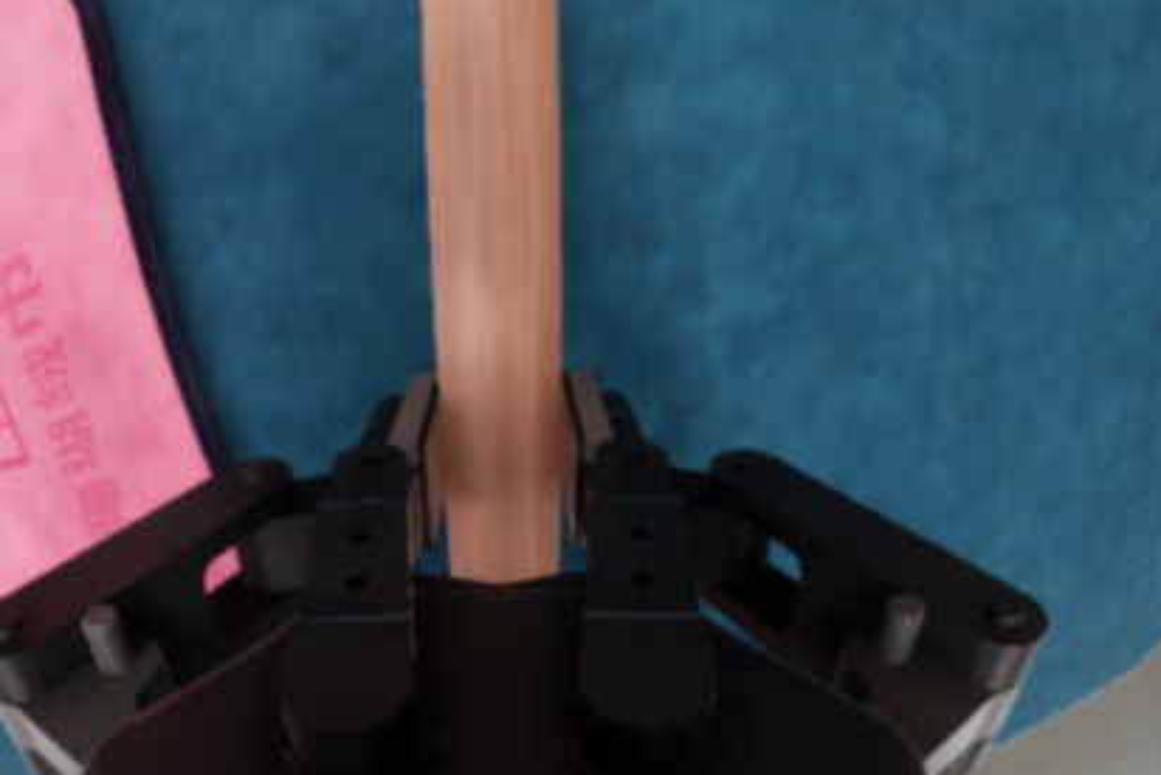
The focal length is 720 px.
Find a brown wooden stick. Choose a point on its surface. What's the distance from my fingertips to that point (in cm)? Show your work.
Where the fingertips would meet: at (502, 426), depth ≈ 15.1 cm
Brown wooden stick: at (472, 26), depth ≈ 11.6 cm
Forward = object depth - fingertip depth = 11.6 - 15.1 = -3.5 cm
Right of the fingertips ≈ -0.5 cm
Down from the fingertips ≈ -7.3 cm
Straight-line distance = √(forward² + right² + down²) = √((-3.5)² + (-0.5)² + (-7.3)²) = 8.1 cm
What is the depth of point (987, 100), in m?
0.191
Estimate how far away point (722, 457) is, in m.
0.109
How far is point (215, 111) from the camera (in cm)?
19.6
